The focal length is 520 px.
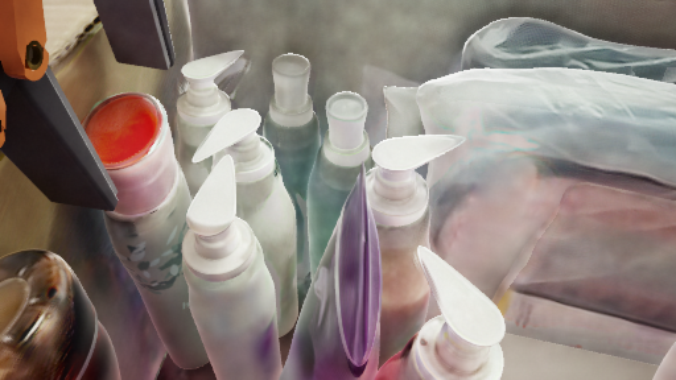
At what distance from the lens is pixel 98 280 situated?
231mm

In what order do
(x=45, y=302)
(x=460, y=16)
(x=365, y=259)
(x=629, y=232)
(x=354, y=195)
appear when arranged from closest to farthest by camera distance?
(x=45, y=302) → (x=365, y=259) → (x=354, y=195) → (x=629, y=232) → (x=460, y=16)

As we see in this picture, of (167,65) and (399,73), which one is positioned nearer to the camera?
(167,65)

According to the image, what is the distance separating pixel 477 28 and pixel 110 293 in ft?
0.724

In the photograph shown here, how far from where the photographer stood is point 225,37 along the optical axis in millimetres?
275

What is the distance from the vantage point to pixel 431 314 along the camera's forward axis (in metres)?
0.308

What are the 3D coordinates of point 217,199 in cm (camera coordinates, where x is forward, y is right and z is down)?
(19.5, -4.6, 0.4)

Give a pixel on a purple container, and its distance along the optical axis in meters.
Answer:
(329, 325), 0.185 meters

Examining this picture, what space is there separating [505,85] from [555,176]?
0.046 metres

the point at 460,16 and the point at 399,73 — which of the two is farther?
the point at 399,73

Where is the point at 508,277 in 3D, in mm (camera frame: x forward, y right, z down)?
(269, 89, 46)

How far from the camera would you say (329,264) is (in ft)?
0.657

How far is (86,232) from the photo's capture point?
21.3 centimetres

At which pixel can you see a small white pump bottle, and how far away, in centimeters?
(233,325), 22.5 centimeters

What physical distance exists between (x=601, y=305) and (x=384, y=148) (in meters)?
0.145

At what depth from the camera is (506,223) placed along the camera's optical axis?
0.814ft

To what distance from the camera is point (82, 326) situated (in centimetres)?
15.0

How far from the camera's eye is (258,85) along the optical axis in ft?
0.974

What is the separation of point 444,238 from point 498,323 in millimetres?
109
